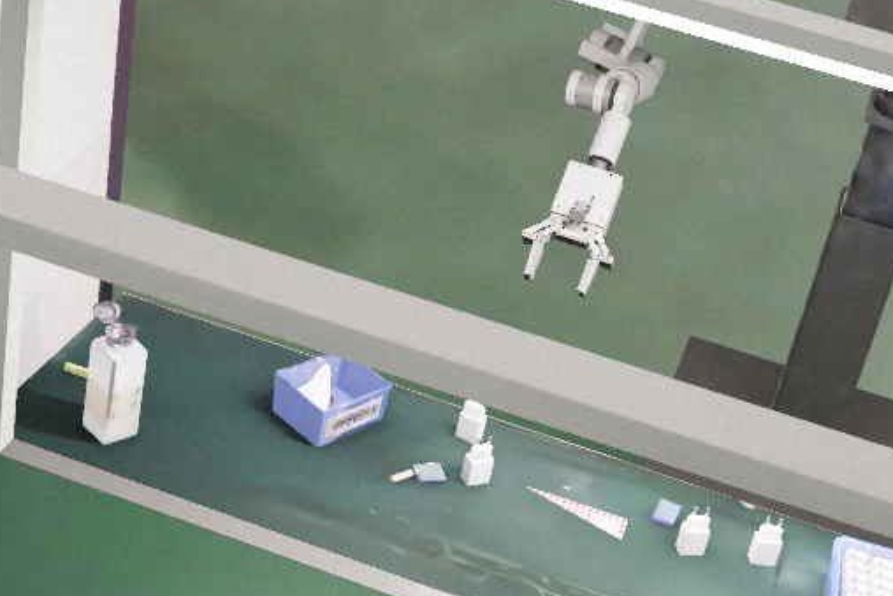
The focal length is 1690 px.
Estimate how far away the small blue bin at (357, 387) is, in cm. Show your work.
Physical span ≈ 16.7 cm
Edges: (279, 415), (382, 378)
Apparent span = √((382 − 279)² + (415 − 378)²) = 109 px
Depth = focal length × physical span ÷ apparent span = 1690 × 16.7 ÷ 109 = 258.9 cm
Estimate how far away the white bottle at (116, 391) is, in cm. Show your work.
Physical span ≈ 8.0 cm
Edges: (86, 388), (142, 394)
Apparent span = √((142 − 86)² + (394 − 388)²) = 56 px
Depth = focal length × physical span ÷ apparent span = 1690 × 8.0 ÷ 56 = 241.4 cm
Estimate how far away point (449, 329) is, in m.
1.252
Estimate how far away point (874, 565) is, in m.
2.418
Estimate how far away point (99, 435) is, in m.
2.441
